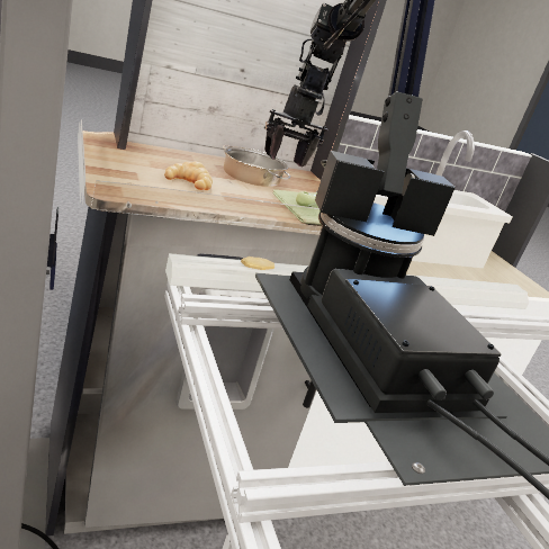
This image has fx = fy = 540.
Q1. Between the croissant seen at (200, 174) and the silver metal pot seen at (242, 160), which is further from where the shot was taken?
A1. silver metal pot

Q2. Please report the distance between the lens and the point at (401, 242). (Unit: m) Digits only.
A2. 0.451

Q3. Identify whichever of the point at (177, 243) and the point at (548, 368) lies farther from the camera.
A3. point at (548, 368)

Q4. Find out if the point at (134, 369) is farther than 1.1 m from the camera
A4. nope

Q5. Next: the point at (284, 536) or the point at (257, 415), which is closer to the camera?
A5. point at (257, 415)

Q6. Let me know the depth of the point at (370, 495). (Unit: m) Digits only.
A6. 0.335

